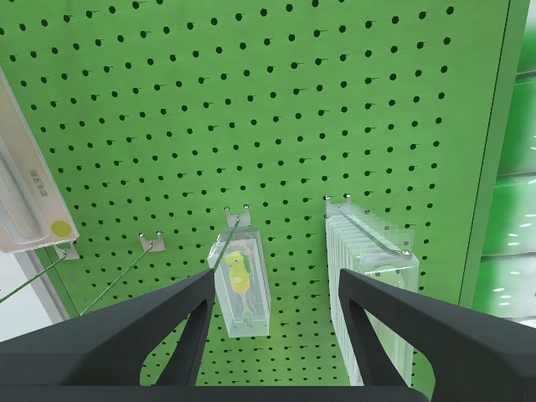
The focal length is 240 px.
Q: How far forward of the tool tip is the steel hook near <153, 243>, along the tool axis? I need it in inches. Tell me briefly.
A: Something like 8.1 in.
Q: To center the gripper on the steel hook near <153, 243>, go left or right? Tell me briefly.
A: It's left for the steel hook near <153, 243>.
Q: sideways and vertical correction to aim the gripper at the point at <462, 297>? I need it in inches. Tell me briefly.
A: Jog 10.6 in to the right and 6.2 in down.
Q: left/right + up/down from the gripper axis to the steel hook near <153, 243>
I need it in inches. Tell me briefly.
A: Go 6.3 in to the left and 3.2 in down.
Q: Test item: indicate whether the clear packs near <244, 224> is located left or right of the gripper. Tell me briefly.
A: Left, as far as I can tell.
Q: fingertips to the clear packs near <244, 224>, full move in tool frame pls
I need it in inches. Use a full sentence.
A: Go 1.3 in to the left, 1.9 in down and 7.6 in forward.
